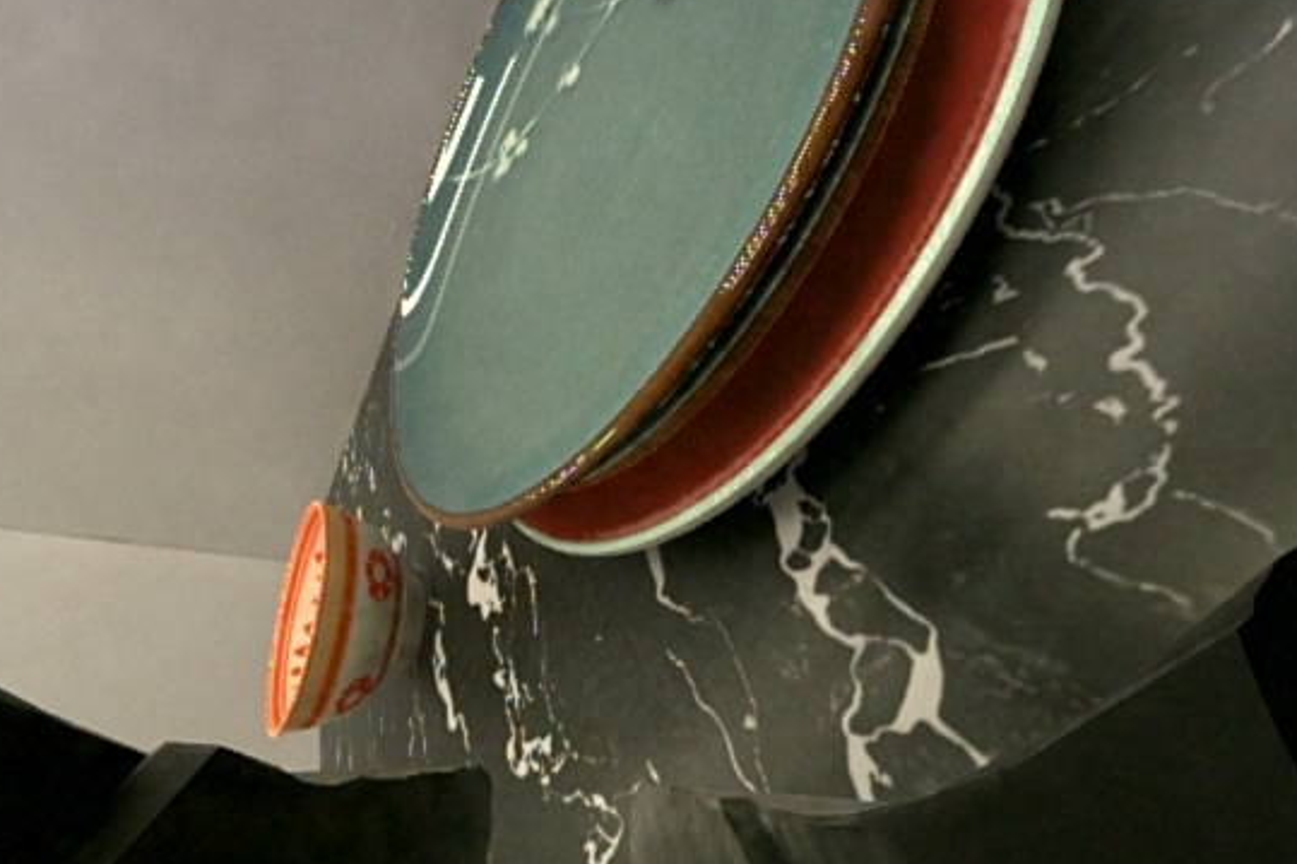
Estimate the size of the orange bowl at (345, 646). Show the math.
Actual size ≈ 9.2 cm
Edge pixels: (331, 721), (370, 525)
Size in pixels = √((370 - 331)² + (721 - 525)²) = 200 px
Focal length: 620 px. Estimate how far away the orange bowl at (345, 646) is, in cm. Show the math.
Distance from the camera = focal length · actual size / size in pixels = 620 · 9.2 / 200 = 28.5 cm
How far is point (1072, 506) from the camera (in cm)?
9.8
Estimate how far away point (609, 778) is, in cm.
17.7
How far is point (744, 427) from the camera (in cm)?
13.6
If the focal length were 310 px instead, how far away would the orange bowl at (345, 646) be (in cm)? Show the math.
Distance from the camera = focal length · actual size / size in pixels = 310 · 9.2 / 200 = 14.3 cm
